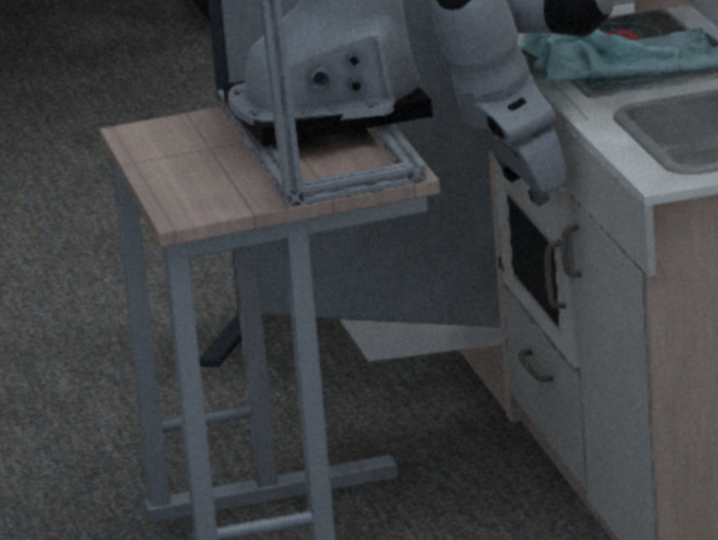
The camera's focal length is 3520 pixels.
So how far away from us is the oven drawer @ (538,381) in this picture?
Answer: 4.36 m from the camera.
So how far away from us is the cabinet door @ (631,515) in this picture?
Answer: 4.05 m from the camera.
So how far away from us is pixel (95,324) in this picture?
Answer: 4.93 m from the camera.
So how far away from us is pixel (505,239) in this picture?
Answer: 4.39 m from the camera.
